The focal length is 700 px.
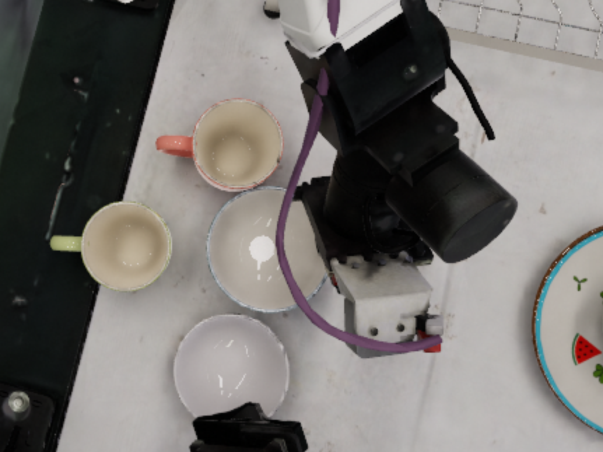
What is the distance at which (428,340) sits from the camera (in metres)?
0.489

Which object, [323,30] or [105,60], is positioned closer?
[323,30]

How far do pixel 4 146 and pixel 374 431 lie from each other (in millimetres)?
482

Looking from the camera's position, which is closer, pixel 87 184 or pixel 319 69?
pixel 319 69

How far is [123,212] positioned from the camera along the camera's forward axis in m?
0.676

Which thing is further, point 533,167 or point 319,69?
point 533,167

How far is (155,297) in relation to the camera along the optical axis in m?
0.716

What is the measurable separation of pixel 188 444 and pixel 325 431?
14.0 centimetres

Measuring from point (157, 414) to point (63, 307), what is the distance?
14.7 cm

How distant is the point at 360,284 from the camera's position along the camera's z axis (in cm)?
51.6

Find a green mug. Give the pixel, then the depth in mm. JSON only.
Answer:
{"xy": [116, 235], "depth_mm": 705}

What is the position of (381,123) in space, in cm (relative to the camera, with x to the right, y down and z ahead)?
(4.8, -6.6, 46.3)

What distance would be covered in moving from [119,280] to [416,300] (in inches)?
11.54

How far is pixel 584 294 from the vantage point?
762 mm

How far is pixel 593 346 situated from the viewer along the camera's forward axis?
76.3 centimetres

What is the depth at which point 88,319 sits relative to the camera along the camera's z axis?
705 millimetres

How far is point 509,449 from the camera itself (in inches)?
30.28

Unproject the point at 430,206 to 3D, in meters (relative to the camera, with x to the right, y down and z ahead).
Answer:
(0.075, -0.013, 0.453)

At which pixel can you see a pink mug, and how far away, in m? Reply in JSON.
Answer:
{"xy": [244, 158], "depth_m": 0.727}
